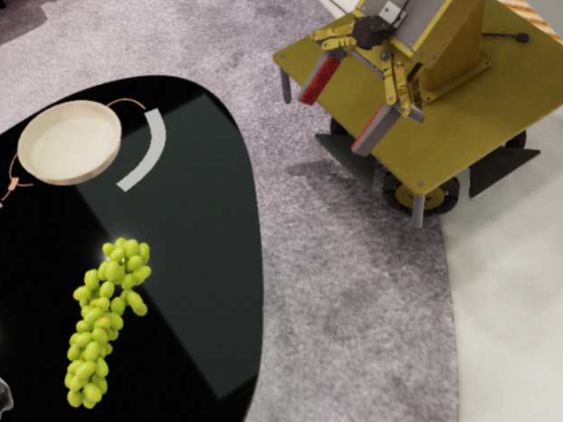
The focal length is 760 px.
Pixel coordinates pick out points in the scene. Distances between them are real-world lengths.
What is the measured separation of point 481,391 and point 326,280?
39.5 centimetres

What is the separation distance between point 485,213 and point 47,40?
1357 mm

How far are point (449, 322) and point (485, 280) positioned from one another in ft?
0.439

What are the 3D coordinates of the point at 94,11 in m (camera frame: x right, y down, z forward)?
(-0.567, -0.606, 2.288)

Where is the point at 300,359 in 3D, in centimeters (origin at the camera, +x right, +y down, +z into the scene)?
(3.8, 30.4, 155.8)

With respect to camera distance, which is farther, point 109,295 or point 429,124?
point 429,124

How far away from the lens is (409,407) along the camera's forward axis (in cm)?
147.8

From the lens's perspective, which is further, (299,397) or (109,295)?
(299,397)

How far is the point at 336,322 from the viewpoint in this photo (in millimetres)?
1600

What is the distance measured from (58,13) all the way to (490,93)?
138.0 cm

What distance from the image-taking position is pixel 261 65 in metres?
2.080

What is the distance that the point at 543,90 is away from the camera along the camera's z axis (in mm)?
1545

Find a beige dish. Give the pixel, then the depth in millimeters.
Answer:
(72, 139), 1458 millimeters

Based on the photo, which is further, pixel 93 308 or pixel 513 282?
pixel 513 282

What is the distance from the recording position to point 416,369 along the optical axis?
152.2 cm

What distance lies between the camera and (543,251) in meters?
1.660

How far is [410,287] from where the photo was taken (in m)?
1.631

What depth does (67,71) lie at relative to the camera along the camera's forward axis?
214.0 cm
